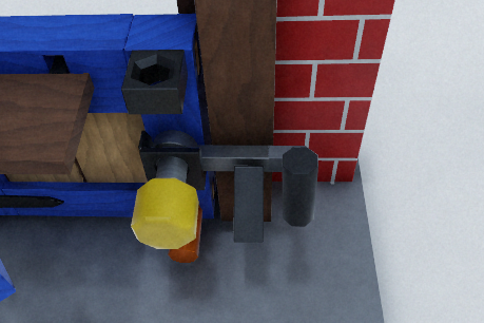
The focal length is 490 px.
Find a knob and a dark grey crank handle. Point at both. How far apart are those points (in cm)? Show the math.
Knob: at (158, 224), depth ≈ 12.9 cm
Dark grey crank handle: at (304, 196), depth ≈ 12.7 cm
Difference in the image plane ≈ 3.9 cm
Depth difference = 12.9 - 12.7 = 0.2 cm
Straight-line distance = √(difference in the image plane² + depth difference²) = √(3.9² + 0.2²) = 3.9 cm
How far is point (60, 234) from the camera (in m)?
0.191
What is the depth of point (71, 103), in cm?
12.6
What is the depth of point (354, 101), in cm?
16.3
